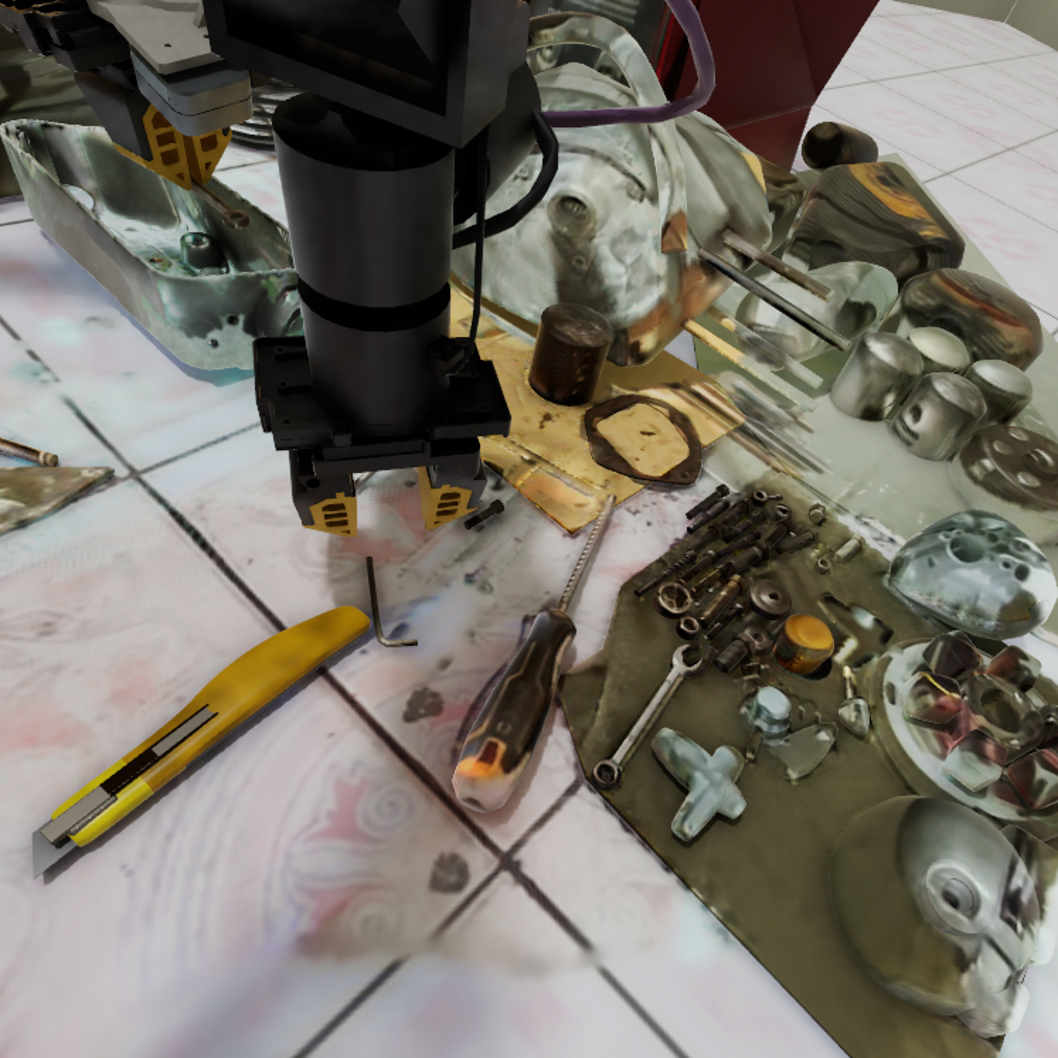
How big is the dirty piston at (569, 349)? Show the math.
Physical size ≈ 7.2 cm
Edge pixels: (553, 403), (583, 306)
Apparent size = √((583 − 553)² + (403 − 306)²) = 102 px
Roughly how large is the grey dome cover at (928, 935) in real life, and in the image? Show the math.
Physical size ≈ 9.2 cm
Edge pixels: (900, 1001), (980, 815)
Apparent size = √((980 − 900)² + (1001 − 815)²) = 202 px
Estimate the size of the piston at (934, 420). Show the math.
Physical size ≈ 7.1 cm
Edge pixels: (912, 453), (965, 378)
Apparent size = √((965 − 912)² + (453 − 378)²) = 92 px
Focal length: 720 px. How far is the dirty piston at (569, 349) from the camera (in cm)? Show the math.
Depth = focal length × physical size / apparent size = 720 × 7.2 / 102 = 50.8 cm
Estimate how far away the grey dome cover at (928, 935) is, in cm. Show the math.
Depth = focal length × physical size / apparent size = 720 × 9.2 / 202 = 32.8 cm
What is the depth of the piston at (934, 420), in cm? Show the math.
Depth = focal length × physical size / apparent size = 720 × 7.1 / 92 = 55.6 cm
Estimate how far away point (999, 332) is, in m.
0.64
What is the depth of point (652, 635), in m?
0.42
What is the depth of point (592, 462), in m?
0.50
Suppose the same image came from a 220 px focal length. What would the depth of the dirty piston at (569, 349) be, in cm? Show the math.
Depth = focal length × physical size / apparent size = 220 × 7.2 / 102 = 15.5 cm
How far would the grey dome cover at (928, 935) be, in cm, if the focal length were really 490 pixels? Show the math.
Depth = focal length × physical size / apparent size = 490 × 9.2 / 202 = 22.3 cm
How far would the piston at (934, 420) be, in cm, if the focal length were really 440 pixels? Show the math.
Depth = focal length × physical size / apparent size = 440 × 7.1 / 92 = 34.0 cm
